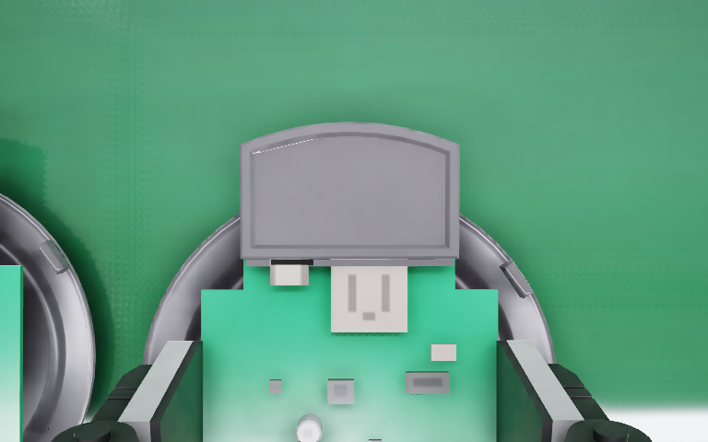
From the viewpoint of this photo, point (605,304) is 183 mm away.
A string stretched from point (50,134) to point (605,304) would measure 144 mm.
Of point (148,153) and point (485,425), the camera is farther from point (148,153).
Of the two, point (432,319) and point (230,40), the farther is point (230,40).
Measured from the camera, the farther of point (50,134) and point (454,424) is point (50,134).
